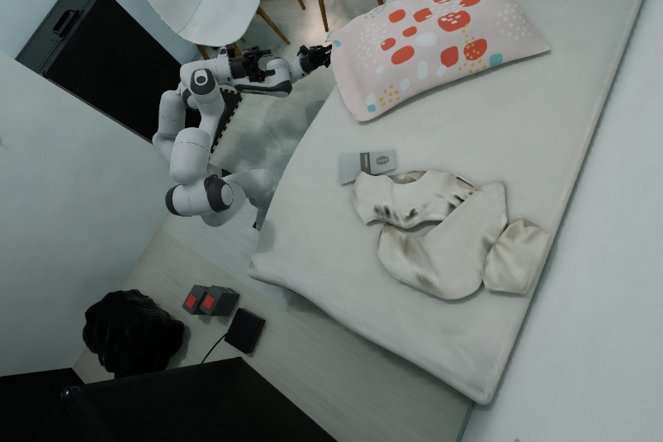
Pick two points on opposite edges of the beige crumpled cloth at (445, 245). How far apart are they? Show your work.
Actual span: about 38.0 cm
Opposite edges: (436, 296), (458, 175)
Span in the image = sqrt((458 - 436)^2 + (296 - 175)^2) = 123 px
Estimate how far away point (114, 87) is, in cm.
165.6
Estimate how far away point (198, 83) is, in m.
1.106
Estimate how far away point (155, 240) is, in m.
1.965
